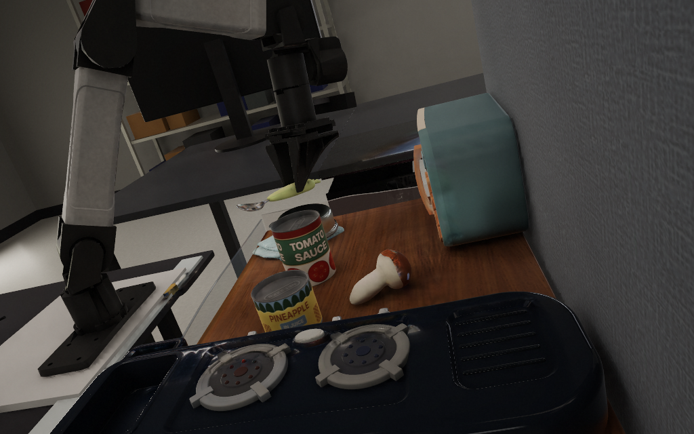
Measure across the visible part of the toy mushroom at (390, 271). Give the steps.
Real size ≈ 6.7 cm
Edge pixels: (367, 300), (404, 255)
Size in the image = √((404 − 367)² + (300 − 255)²) = 58 px
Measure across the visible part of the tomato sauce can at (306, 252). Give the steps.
Real size ≈ 10.5 cm
Edge pixels: (291, 213), (318, 284)
Size in the image = √((318 − 291)² + (284 − 213)²) = 76 px
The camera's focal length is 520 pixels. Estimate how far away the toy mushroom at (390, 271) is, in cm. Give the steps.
Distance from the camera = focal length × real size / size in the image = 520 × 6.7 / 58 = 60.1 cm
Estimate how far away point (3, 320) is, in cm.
87.3
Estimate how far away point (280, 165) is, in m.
0.805
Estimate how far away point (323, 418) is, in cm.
37.4
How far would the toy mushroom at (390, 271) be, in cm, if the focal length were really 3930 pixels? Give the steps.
Distance from the camera = focal length × real size / size in the image = 3930 × 6.7 / 58 = 454.0 cm
